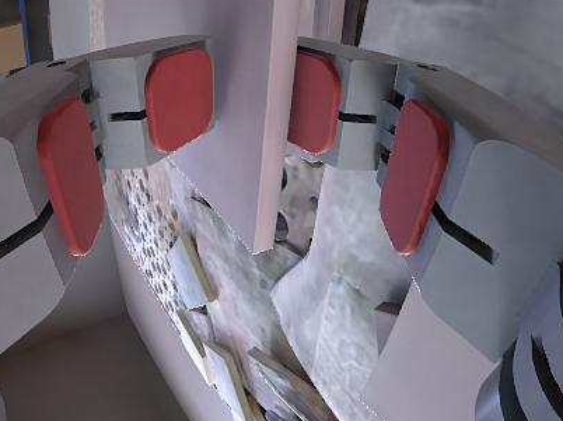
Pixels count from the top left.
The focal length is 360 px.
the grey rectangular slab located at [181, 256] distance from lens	0.49 metres
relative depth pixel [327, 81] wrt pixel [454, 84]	0.02 metres
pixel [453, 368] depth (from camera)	0.12 metres
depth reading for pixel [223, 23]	0.11 metres
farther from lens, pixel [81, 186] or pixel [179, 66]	pixel [179, 66]
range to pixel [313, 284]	0.23 metres
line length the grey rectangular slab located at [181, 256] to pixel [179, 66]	0.42 metres
